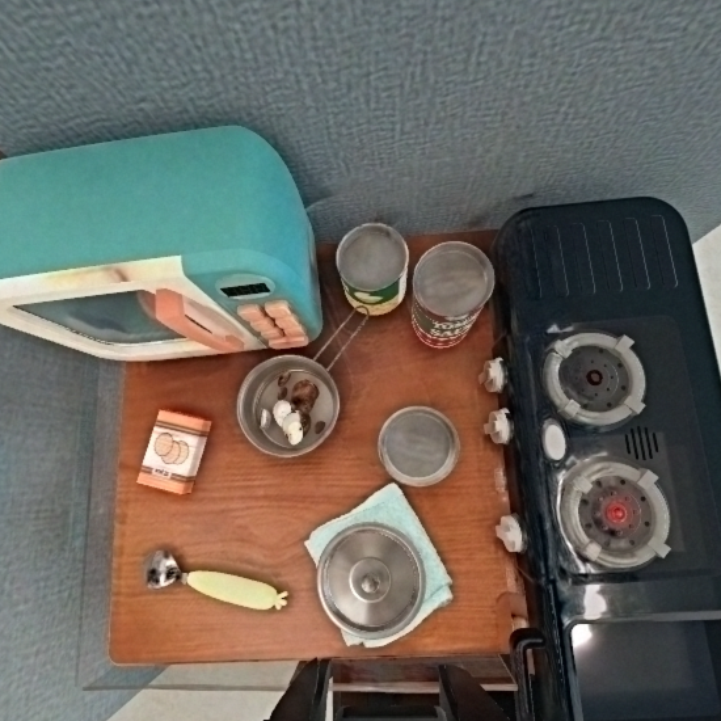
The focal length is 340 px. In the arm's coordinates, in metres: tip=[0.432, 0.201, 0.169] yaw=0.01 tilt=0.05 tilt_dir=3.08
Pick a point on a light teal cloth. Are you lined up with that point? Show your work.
Light teal cloth: pixel (392, 502)
Where the gripper would land: (387, 571)
Offset right in the image ≈ 0.005 m
Offset up in the image ≈ 0.060 m
Image right, in the arm's axes = (cos(yaw), sin(yaw)) = (cos(0.01), sin(0.01)) = (1.000, 0.010)
Image up, in the arm's axes = (-sin(yaw), cos(yaw)) = (-0.010, 1.000)
Move = offset right × image right + offset up × image up = 0.005 × (1.000, 0.010) + 0.060 × (-0.010, 1.000) = (0.004, 0.060) m
New position = tip + move = (0.432, 0.201) + (0.004, 0.060) = (0.436, 0.261) m
Distance to move = √(0.004² + 0.060²) = 0.060 m
Lined up (within 0.02 m)? 0.060 ≥ 0.02, so no
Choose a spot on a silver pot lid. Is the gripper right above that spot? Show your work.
Silver pot lid: pixel (379, 566)
Where the gripper would land: (387, 571)
Offset right in the image ≈ -0.007 m
Offset up in the image ≈ 0.003 m
Image right, in the arm's axes = (cos(yaw), sin(yaw)) = (cos(0.01), sin(0.01)) = (1.000, 0.010)
Image up, in the arm's axes = (-sin(yaw), cos(yaw)) = (-0.010, 1.000)
Move = offset right × image right + offset up × image up = -0.007 × (1.000, 0.010) + 0.003 × (-0.010, 1.000) = (-0.007, 0.003) m
New position = tip + move = (0.432, 0.201) + (-0.007, 0.003) = (0.425, 0.204) m
Distance to move = √((-0.007)² + 0.003²) = 0.008 m
Lined up (within 0.02 m)? 0.008 < 0.02, so yes
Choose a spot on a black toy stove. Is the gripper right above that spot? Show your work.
Black toy stove: pixel (677, 542)
Where the gripper would land: (387, 571)
Offset right in the image ≈ 0.232 m
Offset up in the image ≈ 0.036 m
Image right, in the arm's axes = (cos(yaw), sin(yaw)) = (cos(0.01), sin(0.01)) = (1.000, 0.010)
Image up, in the arm's axes = (-sin(yaw), cos(yaw)) = (-0.010, 1.000)
Move = offset right × image right + offset up × image up = 0.232 × (1.000, 0.010) + 0.036 × (-0.010, 1.000) = (0.232, 0.038) m
New position = tip + move = (0.432, 0.201) + (0.232, 0.038) = (0.664, 0.239) m
Distance to move = √(0.232² + 0.038²) = 0.235 m
Lined up (within 0.02 m)? 0.235 ≥ 0.02, so no
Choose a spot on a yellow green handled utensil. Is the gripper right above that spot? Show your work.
Yellow green handled utensil: pixel (248, 590)
Where the gripper would land: (387, 571)
Offset right in the image ≈ -0.124 m
Offset up in the image ≈ -0.016 m
Image right, in the arm's axes = (cos(yaw), sin(yaw)) = (cos(0.01), sin(0.01)) = (1.000, 0.010)
Image up, in the arm's axes = (-sin(yaw), cos(yaw)) = (-0.010, 1.000)
Move = offset right × image right + offset up × image up = -0.124 × (1.000, 0.010) + (-0.016) × (-0.010, 1.000) = (-0.124, -0.017) m
New position = tip + move = (0.432, 0.201) + (-0.124, -0.017) = (0.308, 0.184) m
Distance to move = √((-0.124)² + (-0.017)²) = 0.125 m
Lined up (within 0.02 m)? 0.125 ≥ 0.02, so no
